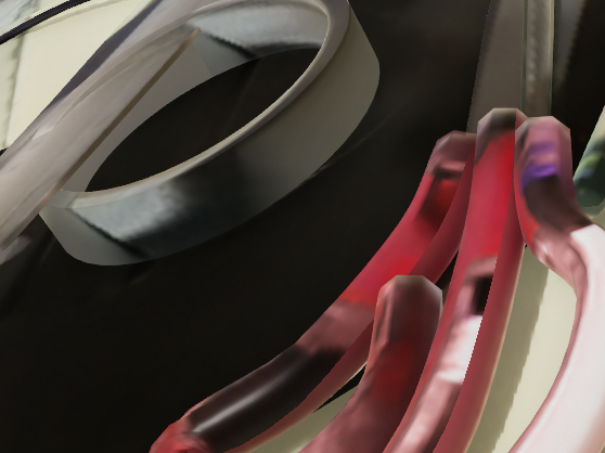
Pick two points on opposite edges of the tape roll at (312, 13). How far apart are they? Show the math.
Physical size ≈ 8.6 cm
Edge pixels: (42, 218), (363, 31)
Size in pixels = √((363 - 42)² + (218 - 31)²) = 371 px
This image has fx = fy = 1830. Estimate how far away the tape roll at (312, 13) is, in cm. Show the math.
Depth = focal length × physical size / size in pixels = 1830 × 8.6 / 371 = 42.4 cm
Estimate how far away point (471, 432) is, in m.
0.309
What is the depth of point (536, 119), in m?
0.365
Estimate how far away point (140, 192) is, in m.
0.404
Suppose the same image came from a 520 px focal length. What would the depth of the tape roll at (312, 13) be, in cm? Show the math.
Depth = focal length × physical size / size in pixels = 520 × 8.6 / 371 = 12.1 cm
